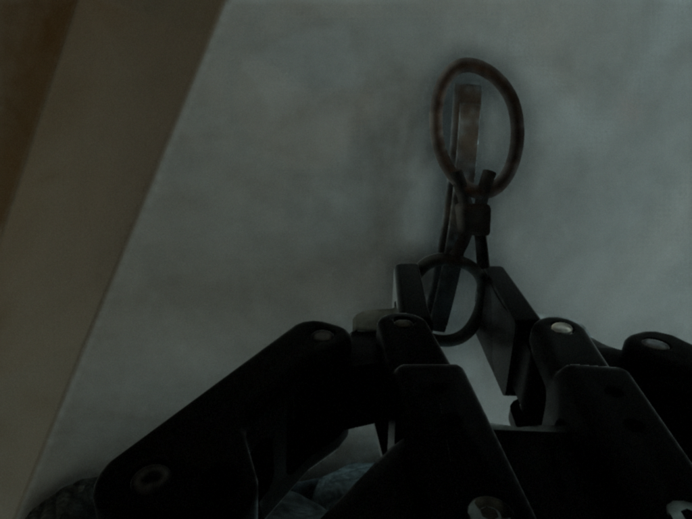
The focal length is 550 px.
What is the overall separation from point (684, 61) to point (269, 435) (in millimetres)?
158

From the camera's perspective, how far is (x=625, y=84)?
0.164 meters

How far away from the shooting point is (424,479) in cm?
7.7

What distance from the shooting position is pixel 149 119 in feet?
0.609

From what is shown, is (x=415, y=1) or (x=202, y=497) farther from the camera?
(x=415, y=1)

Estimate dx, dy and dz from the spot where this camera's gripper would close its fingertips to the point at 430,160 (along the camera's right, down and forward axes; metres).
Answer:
(-0.004, -0.041, 0.005)

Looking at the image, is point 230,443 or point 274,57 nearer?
point 230,443

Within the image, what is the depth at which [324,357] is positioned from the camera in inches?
4.29

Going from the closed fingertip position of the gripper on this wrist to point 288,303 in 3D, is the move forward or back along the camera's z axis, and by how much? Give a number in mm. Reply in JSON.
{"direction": "forward", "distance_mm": 22}

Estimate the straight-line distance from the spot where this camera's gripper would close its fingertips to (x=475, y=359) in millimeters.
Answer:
41

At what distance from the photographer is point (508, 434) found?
92mm

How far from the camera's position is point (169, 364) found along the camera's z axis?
199 mm

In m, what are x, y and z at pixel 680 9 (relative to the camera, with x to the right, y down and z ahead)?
(0.095, -0.071, 0.157)

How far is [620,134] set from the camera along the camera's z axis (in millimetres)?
169

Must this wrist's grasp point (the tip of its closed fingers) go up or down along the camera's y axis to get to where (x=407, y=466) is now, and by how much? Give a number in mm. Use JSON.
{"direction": "down", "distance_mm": 21}

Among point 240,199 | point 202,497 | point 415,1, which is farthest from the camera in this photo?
point 240,199

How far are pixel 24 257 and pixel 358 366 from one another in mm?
225

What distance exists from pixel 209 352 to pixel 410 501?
134 mm

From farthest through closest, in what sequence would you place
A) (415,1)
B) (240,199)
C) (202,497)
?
(240,199)
(415,1)
(202,497)

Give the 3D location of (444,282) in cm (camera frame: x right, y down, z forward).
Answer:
(2.9, 0.7, 16.3)

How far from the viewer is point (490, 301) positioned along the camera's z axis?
0.499 feet

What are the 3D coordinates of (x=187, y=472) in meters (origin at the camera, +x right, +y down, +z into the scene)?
(-0.023, 0.030, 0.078)

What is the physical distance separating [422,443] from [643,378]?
6.1 centimetres

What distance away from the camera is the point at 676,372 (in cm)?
10.9

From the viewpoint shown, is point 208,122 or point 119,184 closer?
point 208,122

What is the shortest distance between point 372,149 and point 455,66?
3.8cm
